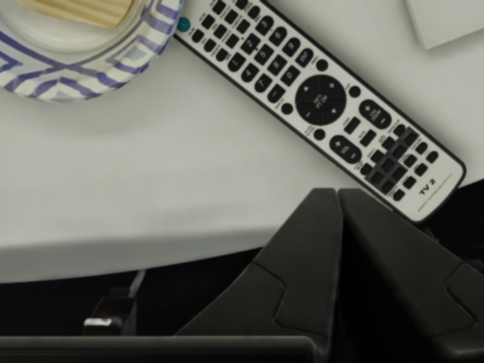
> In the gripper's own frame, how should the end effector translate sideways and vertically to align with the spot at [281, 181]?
Left by 0.009 meters and down by 0.129 meters.
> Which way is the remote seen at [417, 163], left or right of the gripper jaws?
Right.
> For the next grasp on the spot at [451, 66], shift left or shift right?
Right.
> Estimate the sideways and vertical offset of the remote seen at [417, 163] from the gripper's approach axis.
Right by 0.074 meters and down by 0.107 meters.
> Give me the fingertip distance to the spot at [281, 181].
0.298 meters.
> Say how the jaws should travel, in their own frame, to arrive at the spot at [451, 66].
Right by 0.096 meters, down by 0.056 meters and forward by 0.283 meters.
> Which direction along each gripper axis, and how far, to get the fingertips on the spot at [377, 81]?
Right by 0.051 meters, down by 0.065 meters and forward by 0.281 meters.
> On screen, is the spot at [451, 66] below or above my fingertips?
Above.
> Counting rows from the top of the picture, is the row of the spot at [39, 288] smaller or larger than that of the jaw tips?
Larger.
